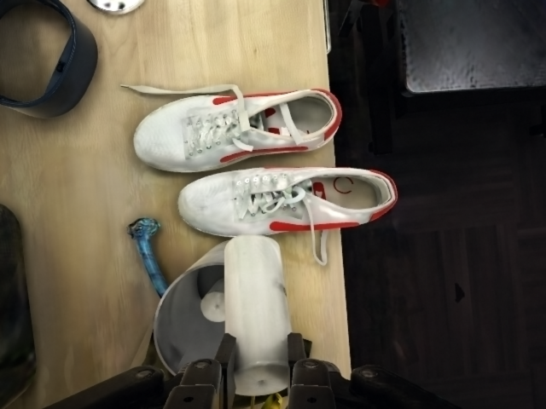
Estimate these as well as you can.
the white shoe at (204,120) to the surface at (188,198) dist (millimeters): 89
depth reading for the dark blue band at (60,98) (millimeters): 356
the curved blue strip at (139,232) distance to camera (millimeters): 367
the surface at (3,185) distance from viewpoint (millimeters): 384
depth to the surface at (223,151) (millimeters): 333
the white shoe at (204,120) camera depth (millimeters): 344
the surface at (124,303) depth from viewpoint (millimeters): 388
